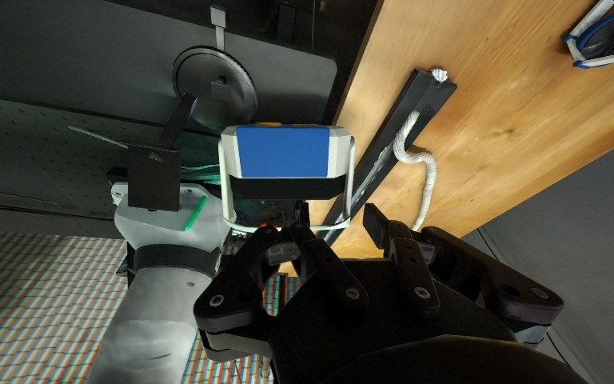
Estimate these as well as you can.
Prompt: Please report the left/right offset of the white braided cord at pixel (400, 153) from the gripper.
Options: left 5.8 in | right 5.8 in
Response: right 5.8 in

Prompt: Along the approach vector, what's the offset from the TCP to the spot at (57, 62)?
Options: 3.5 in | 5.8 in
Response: 5.8 in

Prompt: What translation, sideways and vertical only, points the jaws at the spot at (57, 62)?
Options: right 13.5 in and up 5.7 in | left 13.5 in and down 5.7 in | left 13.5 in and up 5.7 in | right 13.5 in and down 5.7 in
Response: left 13.5 in and up 5.7 in

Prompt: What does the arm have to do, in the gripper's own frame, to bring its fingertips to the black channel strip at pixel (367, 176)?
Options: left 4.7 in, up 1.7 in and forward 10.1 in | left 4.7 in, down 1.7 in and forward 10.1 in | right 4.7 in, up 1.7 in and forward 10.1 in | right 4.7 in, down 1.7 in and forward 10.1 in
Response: right 4.7 in, down 1.7 in and forward 10.1 in

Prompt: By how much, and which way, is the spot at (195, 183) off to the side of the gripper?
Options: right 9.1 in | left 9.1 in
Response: left 9.1 in

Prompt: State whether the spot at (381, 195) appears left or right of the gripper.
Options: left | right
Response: right

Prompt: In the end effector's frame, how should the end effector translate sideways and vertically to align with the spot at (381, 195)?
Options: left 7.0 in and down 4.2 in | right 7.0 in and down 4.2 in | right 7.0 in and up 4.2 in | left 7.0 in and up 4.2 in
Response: right 7.0 in and down 4.2 in

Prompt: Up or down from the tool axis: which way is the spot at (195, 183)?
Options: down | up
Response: down

